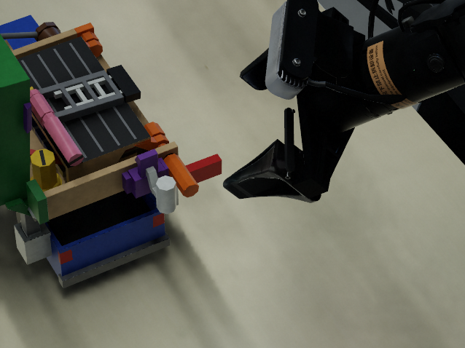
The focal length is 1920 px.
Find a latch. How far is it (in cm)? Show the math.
Location: (162, 188)
Opposite edges: (137, 156), (168, 213)
Size in pixels = √((168 - 137)² + (213 - 156)²) = 65 px
Physical size ≈ 5.3 cm
Distance = focal length · physical size / size in pixels = 1920 · 5.3 / 65 = 156.6 cm
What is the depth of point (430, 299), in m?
1.661
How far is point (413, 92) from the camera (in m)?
1.392
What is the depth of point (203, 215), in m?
1.719
